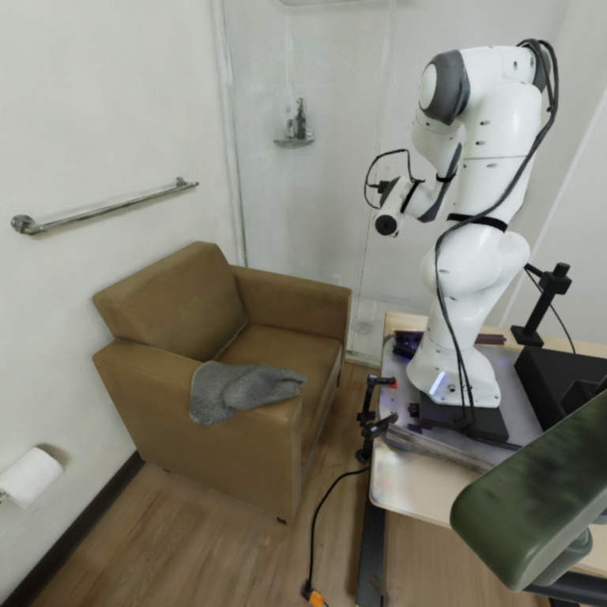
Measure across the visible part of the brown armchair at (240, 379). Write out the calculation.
Physical size ~ 84.3 cm
Opposite edges: (113, 335), (328, 410)
Apparent size = sqrt((328 - 113)**2 + (410 - 335)**2) = 228 px
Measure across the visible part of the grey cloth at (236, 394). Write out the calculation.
Physical size ~ 28.4 cm
Opposite edges: (191, 392), (292, 397)
Apparent size = sqrt((292 - 191)**2 + (397 - 392)**2) = 101 px
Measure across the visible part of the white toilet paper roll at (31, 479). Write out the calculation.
Physical size ~ 11.2 cm
Opposite edges: (15, 462), (44, 492)
Apparent size = sqrt((44 - 15)**2 + (492 - 462)**2) = 42 px
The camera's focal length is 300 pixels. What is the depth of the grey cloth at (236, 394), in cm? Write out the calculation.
Distance from the camera = focal length * physical size / apparent size = 300 * 28.4 / 101 = 84.4 cm
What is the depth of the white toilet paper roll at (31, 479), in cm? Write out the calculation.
Distance from the camera = focal length * physical size / apparent size = 300 * 11.2 / 42 = 80.0 cm
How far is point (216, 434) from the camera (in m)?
0.929
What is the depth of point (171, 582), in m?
1.028
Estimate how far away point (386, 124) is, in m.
1.944
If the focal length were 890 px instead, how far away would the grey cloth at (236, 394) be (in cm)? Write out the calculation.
Distance from the camera = focal length * physical size / apparent size = 890 * 28.4 / 101 = 250.3 cm
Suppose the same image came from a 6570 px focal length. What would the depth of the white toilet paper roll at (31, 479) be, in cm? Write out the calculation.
Distance from the camera = focal length * physical size / apparent size = 6570 * 11.2 / 42 = 1752.0 cm
